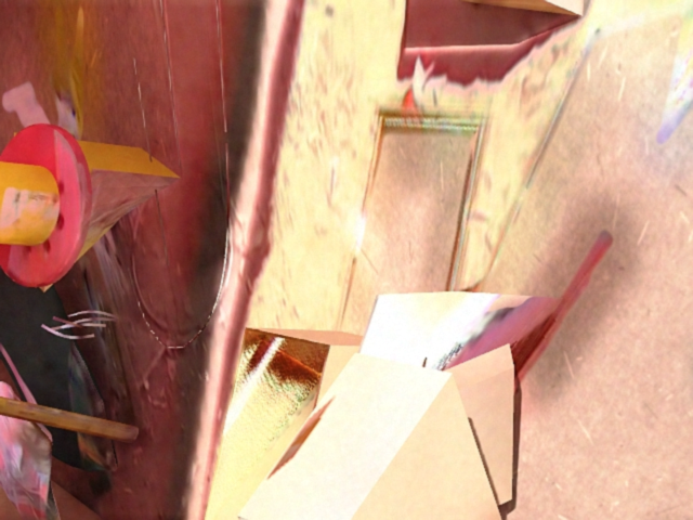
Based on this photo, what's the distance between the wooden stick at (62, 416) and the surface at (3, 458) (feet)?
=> 0.6 ft
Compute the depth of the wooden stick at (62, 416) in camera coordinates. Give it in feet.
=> 14.9 ft
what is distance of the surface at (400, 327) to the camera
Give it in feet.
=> 12.2 ft
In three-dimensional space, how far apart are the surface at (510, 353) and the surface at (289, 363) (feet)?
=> 2.1 ft
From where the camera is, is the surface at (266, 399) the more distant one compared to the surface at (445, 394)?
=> yes
